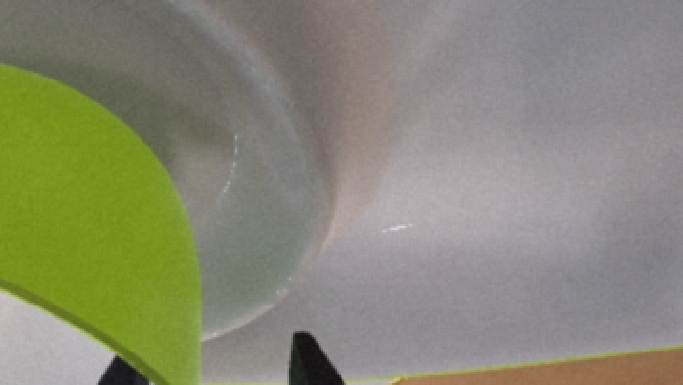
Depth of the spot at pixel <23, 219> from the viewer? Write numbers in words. sixty-eight millimetres
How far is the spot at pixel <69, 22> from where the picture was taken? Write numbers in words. one hundred four millimetres
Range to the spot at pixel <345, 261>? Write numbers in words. one hundred sixty-two millimetres
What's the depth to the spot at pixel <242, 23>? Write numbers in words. eighty-four millimetres
